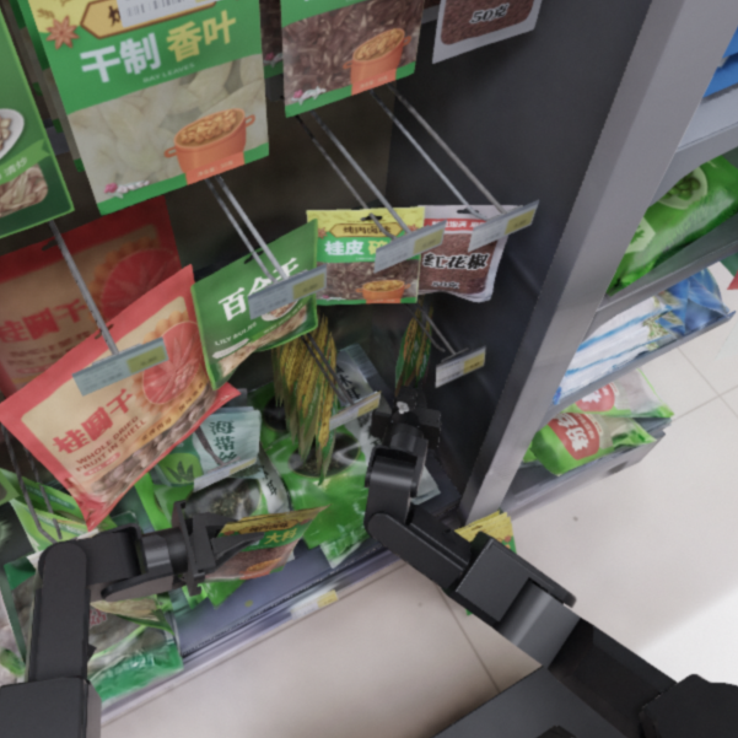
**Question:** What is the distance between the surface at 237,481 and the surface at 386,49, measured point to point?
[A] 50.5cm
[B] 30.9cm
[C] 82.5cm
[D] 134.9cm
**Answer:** [C] 82.5cm

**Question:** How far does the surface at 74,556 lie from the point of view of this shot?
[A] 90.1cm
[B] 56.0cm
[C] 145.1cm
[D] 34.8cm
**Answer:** [A] 90.1cm

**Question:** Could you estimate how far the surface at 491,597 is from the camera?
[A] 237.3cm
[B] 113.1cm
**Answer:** [B] 113.1cm

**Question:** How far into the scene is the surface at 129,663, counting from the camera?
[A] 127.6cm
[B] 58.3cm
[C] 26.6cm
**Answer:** [A] 127.6cm

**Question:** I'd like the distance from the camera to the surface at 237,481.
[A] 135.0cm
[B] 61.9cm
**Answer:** [A] 135.0cm

